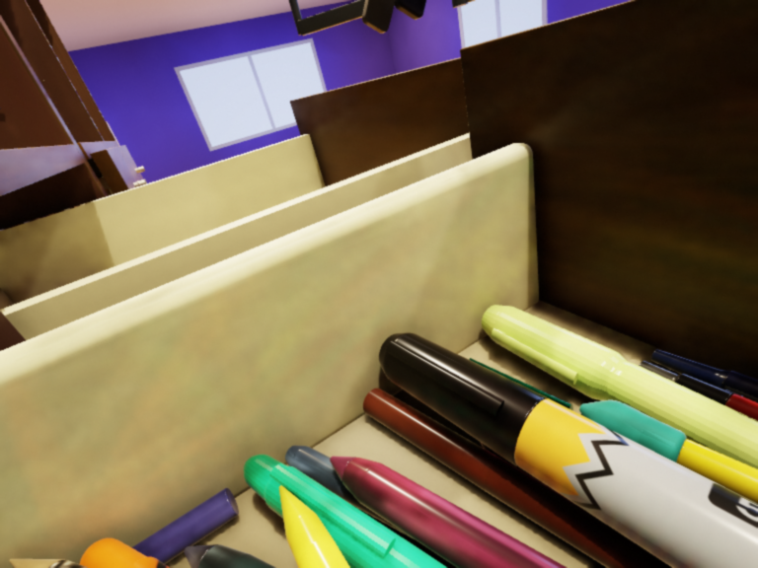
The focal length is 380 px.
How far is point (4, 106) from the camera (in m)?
0.333
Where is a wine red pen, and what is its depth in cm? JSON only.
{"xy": [441, 523], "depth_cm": 8.6}
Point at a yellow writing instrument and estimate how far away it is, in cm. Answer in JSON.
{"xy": [324, 549], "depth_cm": 7.1}
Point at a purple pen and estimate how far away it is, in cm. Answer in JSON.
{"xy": [164, 545], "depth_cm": 10.9}
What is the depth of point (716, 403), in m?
0.100
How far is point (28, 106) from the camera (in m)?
0.340
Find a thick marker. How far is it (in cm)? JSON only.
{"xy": [619, 477], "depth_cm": 7.8}
